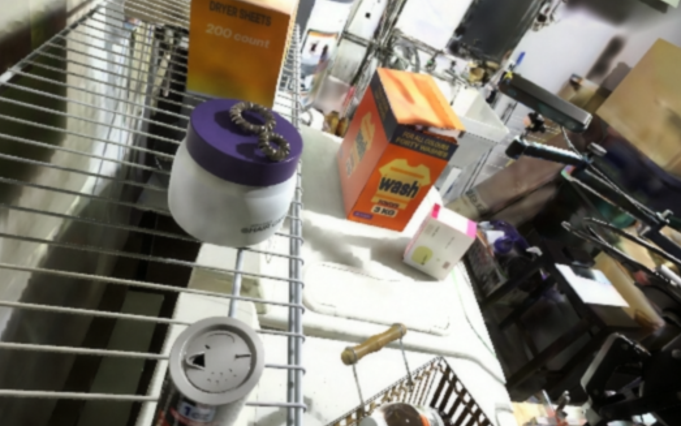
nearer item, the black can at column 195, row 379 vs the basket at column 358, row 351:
black can
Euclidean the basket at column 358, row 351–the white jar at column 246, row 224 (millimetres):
277
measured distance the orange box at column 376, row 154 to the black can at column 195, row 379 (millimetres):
704
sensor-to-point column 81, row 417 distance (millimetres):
1237
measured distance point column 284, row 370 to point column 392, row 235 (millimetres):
437
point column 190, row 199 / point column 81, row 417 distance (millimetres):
1277
